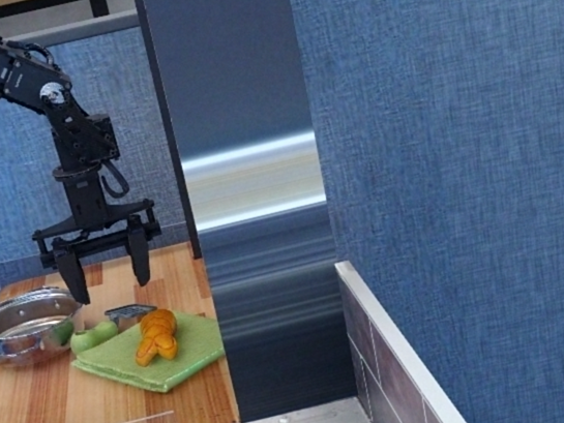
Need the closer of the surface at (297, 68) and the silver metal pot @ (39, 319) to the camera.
The surface at (297, 68), by the look of it.
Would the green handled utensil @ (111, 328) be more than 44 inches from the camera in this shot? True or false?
false
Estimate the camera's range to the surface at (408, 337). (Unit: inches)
Its depth is about 46.8 inches.
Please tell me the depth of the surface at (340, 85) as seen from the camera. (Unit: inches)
Roughly 42.7 inches from the viewpoint.
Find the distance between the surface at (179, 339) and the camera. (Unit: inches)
I'd say 31.0 inches.
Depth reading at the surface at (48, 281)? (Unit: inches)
That's 39.3 inches.
